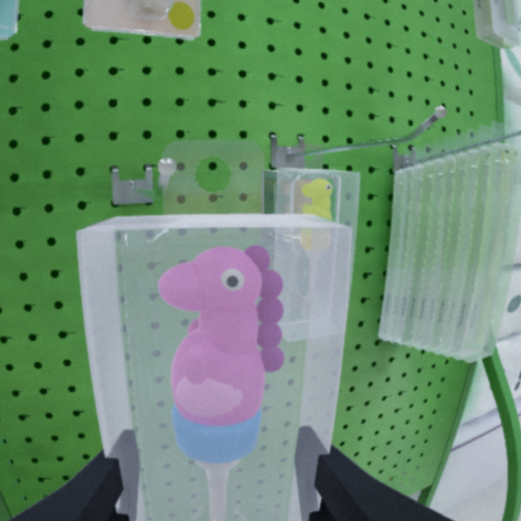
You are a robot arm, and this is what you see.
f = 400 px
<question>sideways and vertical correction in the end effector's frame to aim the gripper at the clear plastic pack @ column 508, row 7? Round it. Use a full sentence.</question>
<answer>The alignment correction needed for the clear plastic pack @ column 508, row 7 in the end effector's frame is 20 cm to the right and 19 cm up.</answer>
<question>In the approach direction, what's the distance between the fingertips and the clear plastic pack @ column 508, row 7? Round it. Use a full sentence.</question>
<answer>Depth-wise, along the approach, the clear plastic pack @ column 508, row 7 lies in front of the fingers by 15 cm.</answer>
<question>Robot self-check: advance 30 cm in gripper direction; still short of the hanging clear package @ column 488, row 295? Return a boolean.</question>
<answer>False</answer>
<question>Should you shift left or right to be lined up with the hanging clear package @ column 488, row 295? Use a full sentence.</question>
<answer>Aligning the TCP with the hanging clear package @ column 488, row 295 requires a shift to the right.</answer>
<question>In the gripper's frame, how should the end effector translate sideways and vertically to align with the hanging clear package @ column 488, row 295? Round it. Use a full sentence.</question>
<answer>In the tool frame, pointing the fingers straight at the hanging clear package @ column 488, row 295 calls for a shift of 21 cm to the right and 2 cm down.</answer>
